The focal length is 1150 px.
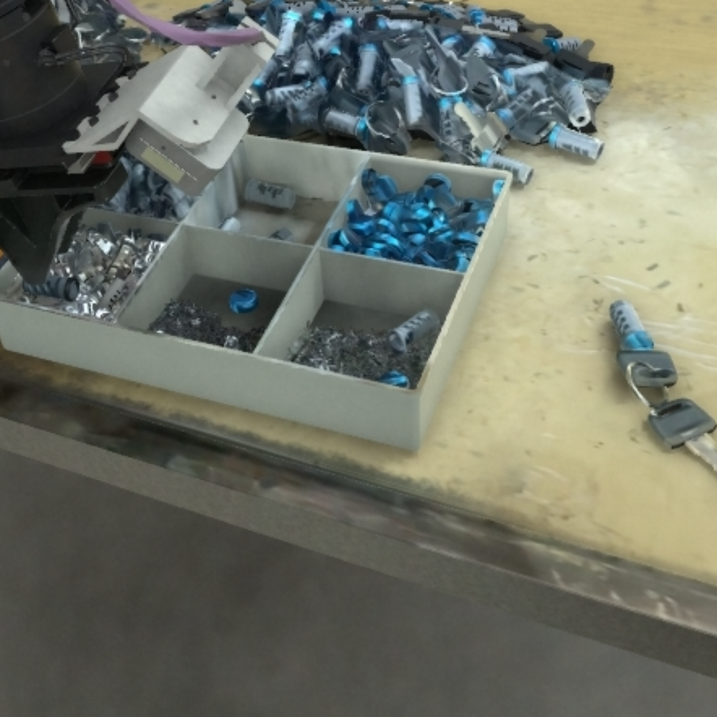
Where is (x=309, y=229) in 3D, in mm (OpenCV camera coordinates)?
(-31, -80, 704)

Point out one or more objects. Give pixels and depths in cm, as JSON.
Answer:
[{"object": "grey compartment box", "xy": [44, 333], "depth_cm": 62.1}]

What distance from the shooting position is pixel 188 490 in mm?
588

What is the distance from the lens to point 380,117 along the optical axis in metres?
0.75

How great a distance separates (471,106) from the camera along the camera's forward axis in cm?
76.1

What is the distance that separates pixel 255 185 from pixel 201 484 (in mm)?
222

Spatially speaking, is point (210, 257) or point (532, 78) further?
point (532, 78)

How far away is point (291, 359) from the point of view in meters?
0.61

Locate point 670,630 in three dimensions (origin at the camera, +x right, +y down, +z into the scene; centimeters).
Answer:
(12.9, 11.3, 51.7)

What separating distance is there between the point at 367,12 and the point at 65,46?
34.9 centimetres

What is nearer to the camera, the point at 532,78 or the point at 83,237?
the point at 83,237

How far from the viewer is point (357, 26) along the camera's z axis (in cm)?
79.4

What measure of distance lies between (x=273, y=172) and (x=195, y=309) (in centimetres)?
12.2

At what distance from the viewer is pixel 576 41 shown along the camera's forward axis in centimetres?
82.2

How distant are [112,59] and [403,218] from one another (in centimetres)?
31.8

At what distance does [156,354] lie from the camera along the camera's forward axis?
0.60 metres

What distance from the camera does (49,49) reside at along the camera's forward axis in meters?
0.50
